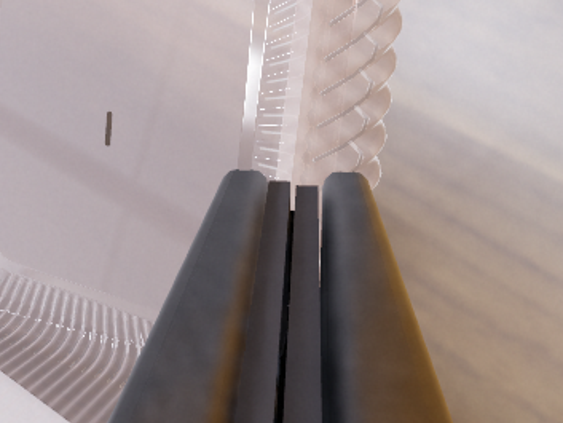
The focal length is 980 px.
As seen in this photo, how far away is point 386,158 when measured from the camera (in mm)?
187

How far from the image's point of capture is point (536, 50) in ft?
0.554

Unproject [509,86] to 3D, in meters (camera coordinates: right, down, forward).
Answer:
(0.040, -0.022, 0.172)

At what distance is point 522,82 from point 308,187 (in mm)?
95

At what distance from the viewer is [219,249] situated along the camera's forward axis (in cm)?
6.9

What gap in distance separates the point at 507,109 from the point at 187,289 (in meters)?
0.122

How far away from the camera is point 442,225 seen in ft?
0.599

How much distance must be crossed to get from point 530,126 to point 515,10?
20mm

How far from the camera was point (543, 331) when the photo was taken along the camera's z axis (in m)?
0.175

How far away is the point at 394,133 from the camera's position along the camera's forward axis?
0.185 metres

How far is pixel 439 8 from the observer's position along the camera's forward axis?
6.98 inches

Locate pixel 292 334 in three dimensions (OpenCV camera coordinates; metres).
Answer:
(0.001, 0.008, 0.060)

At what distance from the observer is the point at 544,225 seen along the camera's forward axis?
0.565ft

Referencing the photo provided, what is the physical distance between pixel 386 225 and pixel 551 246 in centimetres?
3.3

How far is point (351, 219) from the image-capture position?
7.5 cm

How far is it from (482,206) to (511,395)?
0.036 metres

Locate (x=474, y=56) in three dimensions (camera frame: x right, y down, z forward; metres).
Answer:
(0.035, -0.028, 0.175)

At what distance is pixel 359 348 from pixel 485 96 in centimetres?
12.7
